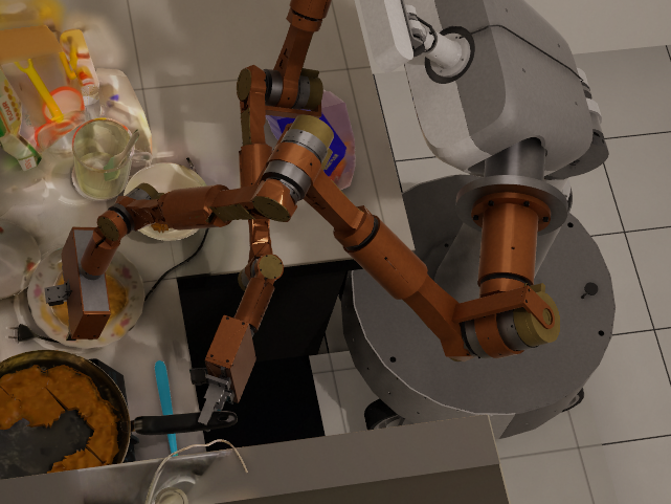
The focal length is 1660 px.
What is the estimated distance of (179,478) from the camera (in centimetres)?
216.6

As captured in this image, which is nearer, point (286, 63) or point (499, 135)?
point (499, 135)

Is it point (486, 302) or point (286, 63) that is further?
point (286, 63)

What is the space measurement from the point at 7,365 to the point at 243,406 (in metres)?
0.972

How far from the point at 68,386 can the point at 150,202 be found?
42.8 centimetres

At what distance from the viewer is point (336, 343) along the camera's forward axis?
3.666m

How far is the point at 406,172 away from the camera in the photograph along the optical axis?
3.888m

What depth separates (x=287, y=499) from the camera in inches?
85.62

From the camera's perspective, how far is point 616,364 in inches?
147.40

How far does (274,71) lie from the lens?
9.397 ft

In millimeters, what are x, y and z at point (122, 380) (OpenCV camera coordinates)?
(-364, 221, 2832)

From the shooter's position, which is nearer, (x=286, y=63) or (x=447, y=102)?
(x=447, y=102)

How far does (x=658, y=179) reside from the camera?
3.979m

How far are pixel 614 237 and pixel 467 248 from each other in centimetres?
85.3

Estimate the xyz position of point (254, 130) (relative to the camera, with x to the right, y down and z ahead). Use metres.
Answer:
(-0.137, -0.207, 2.824)

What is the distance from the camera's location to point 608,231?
3.896 metres

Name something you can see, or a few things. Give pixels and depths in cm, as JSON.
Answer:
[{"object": "frying pan", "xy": [8, 460], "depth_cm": 262.4}, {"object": "green food packet", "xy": [8, 108], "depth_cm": 290.2}, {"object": "clear cup", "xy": [107, 185], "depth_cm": 295.5}]

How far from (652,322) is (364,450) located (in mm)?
1728
